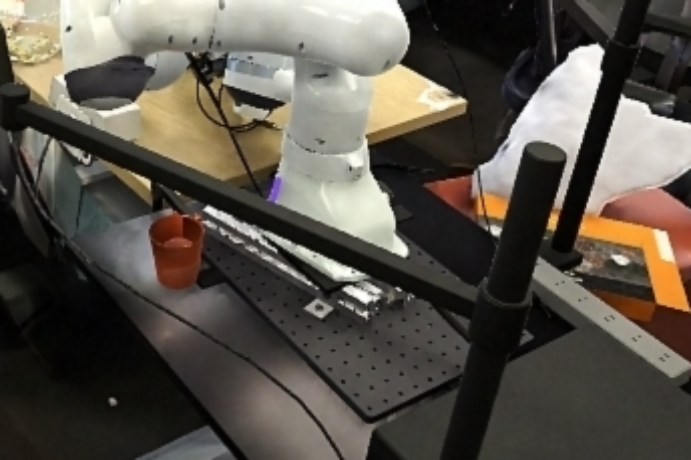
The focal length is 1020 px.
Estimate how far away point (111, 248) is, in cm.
148.9
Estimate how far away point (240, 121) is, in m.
1.84
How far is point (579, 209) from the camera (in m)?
1.51
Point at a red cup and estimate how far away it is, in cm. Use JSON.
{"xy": [183, 230], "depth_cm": 143.9}
